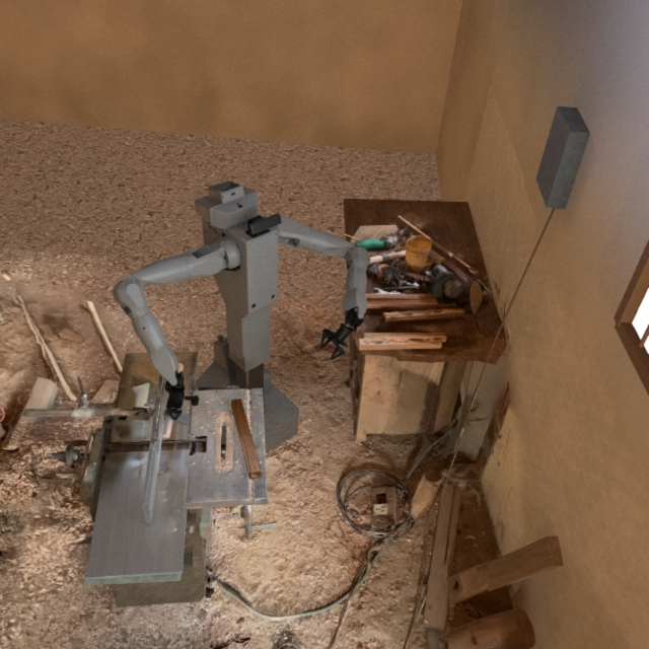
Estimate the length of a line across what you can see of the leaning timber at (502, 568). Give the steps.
Physical size ≈ 12.9 cm
Edges: (498, 557), (508, 584)
Size in pixels = √((508 − 498)² + (584 − 557)²) = 29 px
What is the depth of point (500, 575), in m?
3.059
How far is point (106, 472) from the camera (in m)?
2.853
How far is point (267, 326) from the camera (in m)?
3.537
